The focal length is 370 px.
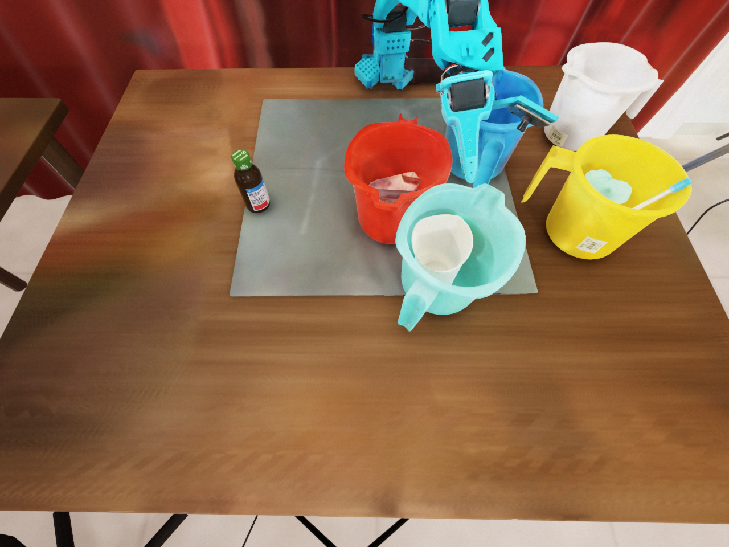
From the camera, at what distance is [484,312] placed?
460mm

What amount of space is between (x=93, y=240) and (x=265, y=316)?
0.280 m

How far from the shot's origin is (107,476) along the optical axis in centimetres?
37.0

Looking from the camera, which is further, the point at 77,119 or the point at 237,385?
the point at 77,119

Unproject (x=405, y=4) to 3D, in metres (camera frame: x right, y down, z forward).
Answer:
(0.048, -0.312, 0.423)

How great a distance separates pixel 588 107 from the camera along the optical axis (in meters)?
0.526

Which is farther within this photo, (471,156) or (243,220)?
(243,220)

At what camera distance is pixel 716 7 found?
855mm

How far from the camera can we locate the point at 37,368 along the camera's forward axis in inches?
16.66

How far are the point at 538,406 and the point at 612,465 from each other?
0.280 ft

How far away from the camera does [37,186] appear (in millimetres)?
1391

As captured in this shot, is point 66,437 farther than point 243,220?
No

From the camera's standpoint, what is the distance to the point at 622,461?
0.378 meters

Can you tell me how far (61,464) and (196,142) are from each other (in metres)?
0.477

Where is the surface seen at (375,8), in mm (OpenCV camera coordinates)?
(15, -390, 538)

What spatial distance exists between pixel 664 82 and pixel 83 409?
1499 millimetres

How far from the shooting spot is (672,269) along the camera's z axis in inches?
19.39
